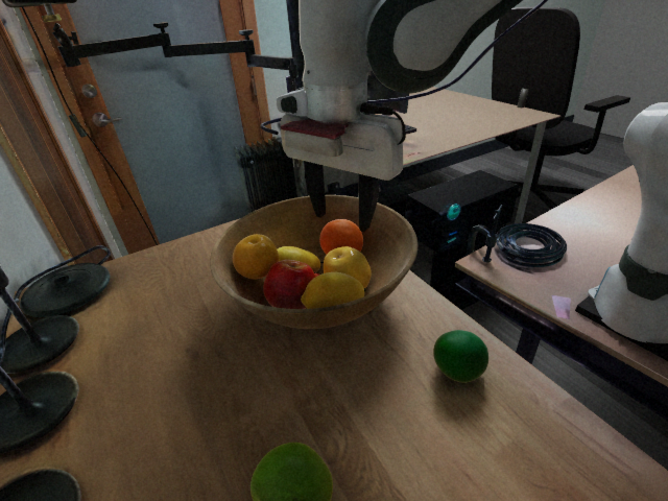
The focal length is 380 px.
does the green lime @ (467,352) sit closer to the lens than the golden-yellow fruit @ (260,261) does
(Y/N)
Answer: Y
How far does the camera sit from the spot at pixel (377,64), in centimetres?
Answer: Around 41.2 centimeters.
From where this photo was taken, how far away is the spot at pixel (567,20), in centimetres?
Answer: About 168.6 centimeters from the camera.
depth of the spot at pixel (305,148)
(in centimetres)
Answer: 52.2 centimeters, roughly.
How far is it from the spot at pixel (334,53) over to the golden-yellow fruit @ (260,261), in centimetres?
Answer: My estimate is 30.3 centimeters.
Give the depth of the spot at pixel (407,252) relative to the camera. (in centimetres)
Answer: Its depth is about 57.8 centimeters.
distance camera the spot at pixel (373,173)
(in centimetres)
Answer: The spot at pixel (373,173) sits about 54.0 centimeters away.
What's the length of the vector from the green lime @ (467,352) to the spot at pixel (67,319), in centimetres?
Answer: I get 63.5 centimeters.
